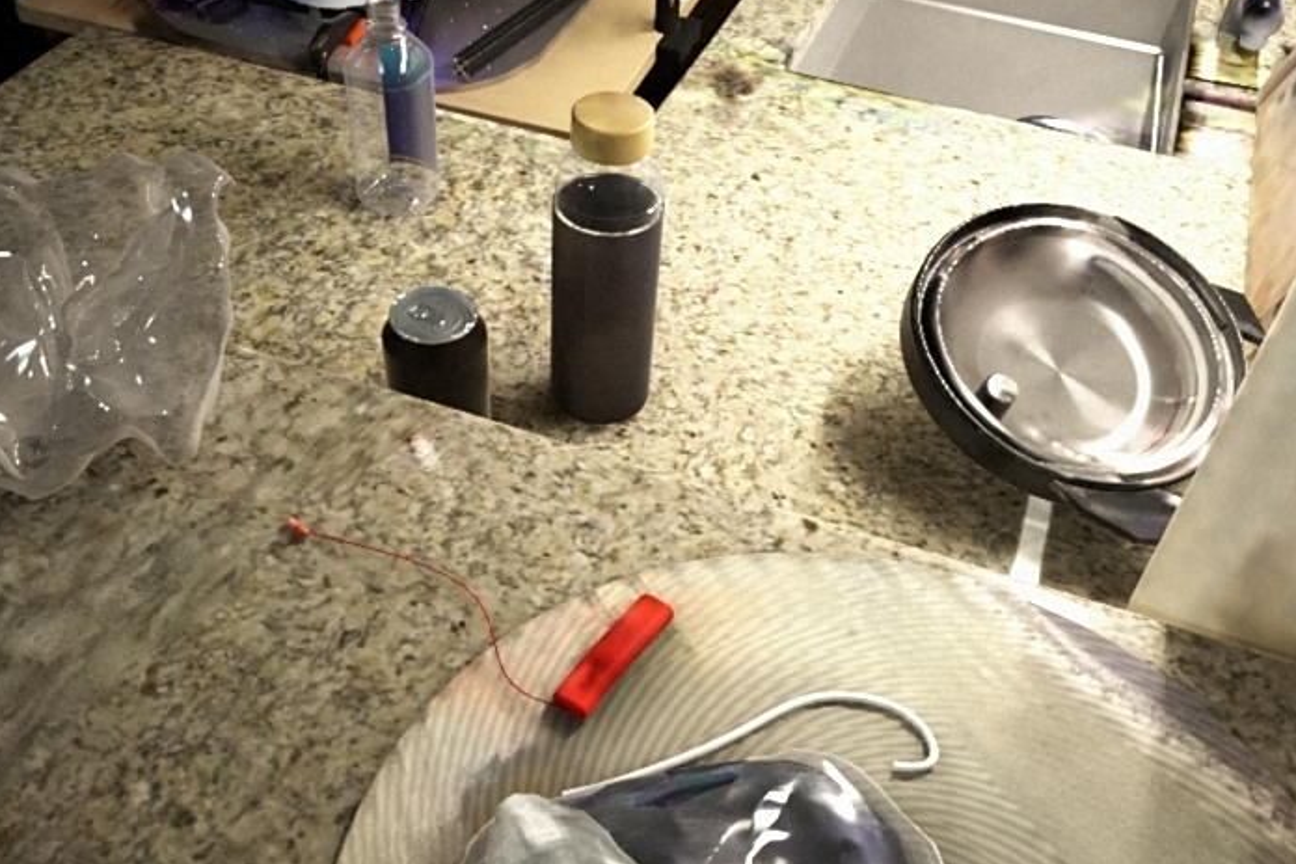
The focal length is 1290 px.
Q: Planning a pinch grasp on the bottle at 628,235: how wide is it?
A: Approximately 6.9 centimetres.
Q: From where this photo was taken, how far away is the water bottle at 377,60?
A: Approximately 98.3 centimetres.
